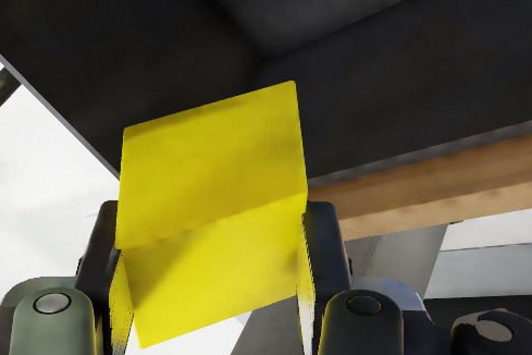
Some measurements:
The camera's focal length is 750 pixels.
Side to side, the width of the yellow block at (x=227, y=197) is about four centimetres.
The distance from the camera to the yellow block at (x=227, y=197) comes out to fourteen centimetres.
